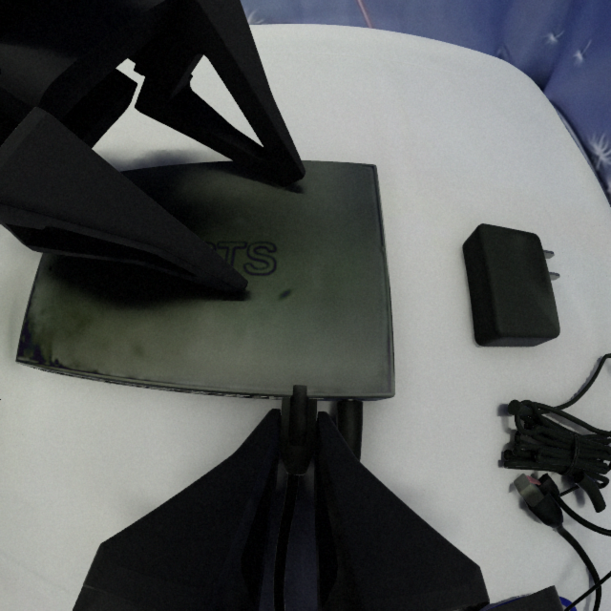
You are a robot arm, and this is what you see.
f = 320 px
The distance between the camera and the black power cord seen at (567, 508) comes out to 82mm.
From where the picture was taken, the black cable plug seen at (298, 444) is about 95mm away.
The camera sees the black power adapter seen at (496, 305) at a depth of 113mm.
